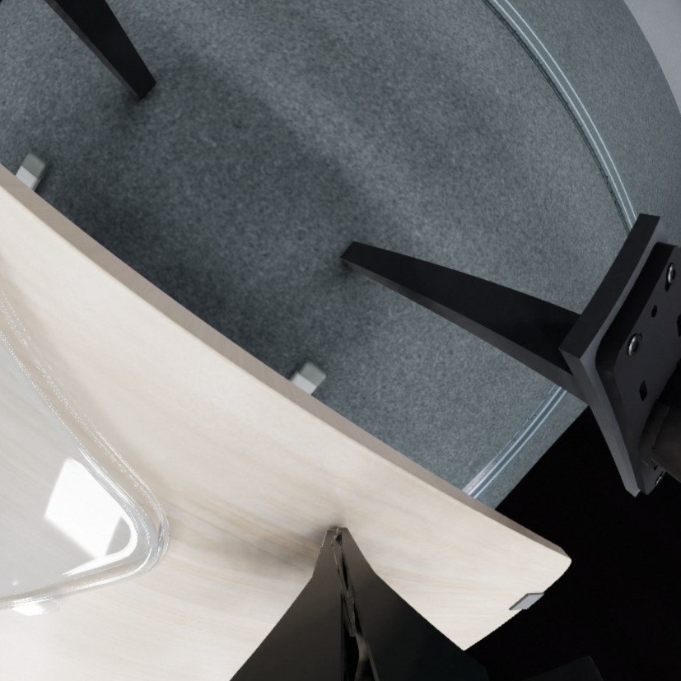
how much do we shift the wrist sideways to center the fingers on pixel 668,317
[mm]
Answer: Right 146 mm.
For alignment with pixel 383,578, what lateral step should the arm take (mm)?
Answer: Right 22 mm.
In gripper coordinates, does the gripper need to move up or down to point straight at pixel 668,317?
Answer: Up.
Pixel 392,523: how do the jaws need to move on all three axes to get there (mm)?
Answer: Right 21 mm, up 2 mm, forward 9 mm.
